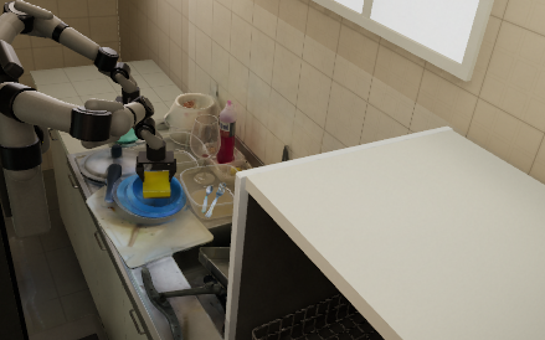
what is distance between the surface at [22, 176] and the yellow sponge at [152, 185]
A. 0.69m B. 0.19m C. 1.31m D. 0.36m
D. 0.36m
Looking at this photo, what's the depth of the yellow sponge at [152, 185]?
A. 0.54m B. 0.94m C. 1.66m D. 0.31m
C. 1.66m
closer one? the surface at [461, 176] / the clear wine glass at [205, 127]
A. the surface at [461, 176] B. the clear wine glass at [205, 127]
A. the surface at [461, 176]
